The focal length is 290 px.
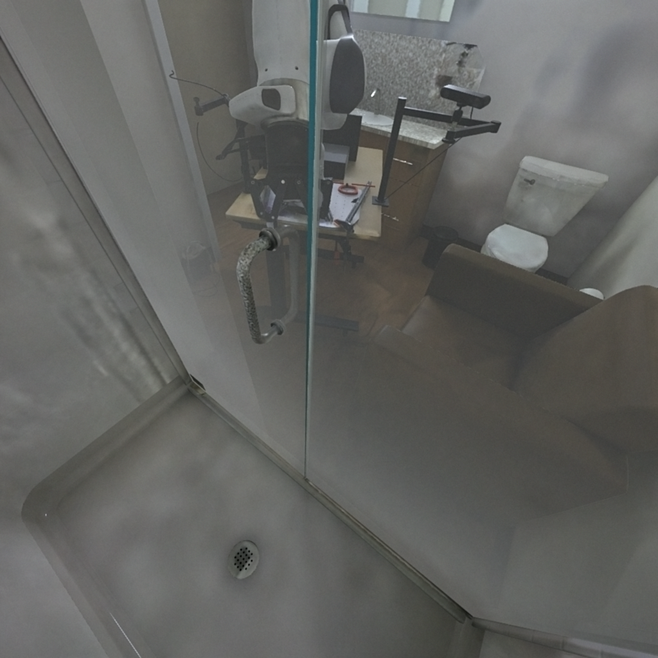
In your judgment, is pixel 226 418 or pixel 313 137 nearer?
pixel 313 137

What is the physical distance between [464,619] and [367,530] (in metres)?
0.41

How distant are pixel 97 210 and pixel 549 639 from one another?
1.60 m

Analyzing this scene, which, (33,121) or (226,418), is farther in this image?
(226,418)

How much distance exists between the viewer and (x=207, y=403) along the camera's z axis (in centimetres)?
145.0

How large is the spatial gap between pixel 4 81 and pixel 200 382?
113.5cm

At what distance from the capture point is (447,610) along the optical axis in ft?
3.31

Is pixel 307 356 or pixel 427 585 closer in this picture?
pixel 307 356

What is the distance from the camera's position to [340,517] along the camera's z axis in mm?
1168

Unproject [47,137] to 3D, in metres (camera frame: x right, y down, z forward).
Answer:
(-0.659, -0.449, 0.671)

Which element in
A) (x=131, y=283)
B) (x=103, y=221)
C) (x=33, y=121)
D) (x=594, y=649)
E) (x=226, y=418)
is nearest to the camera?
(x=594, y=649)

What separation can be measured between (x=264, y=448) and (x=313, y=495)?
0.30 metres

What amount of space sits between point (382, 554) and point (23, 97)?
1683mm

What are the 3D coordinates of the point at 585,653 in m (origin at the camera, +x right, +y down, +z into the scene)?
(0.523, 0.661, 0.584)

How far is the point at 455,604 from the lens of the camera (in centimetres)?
100.7

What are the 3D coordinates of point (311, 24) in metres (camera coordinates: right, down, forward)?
(-0.014, -0.248, 0.233)

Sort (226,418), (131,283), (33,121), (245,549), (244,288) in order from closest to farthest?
1. (244,288)
2. (33,121)
3. (131,283)
4. (245,549)
5. (226,418)

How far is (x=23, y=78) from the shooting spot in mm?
602

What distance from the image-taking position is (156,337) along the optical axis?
120.8 centimetres

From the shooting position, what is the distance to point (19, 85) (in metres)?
0.60

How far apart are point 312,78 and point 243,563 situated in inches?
54.45

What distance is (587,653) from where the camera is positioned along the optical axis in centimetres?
58.0

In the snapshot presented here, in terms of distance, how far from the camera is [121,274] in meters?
0.96
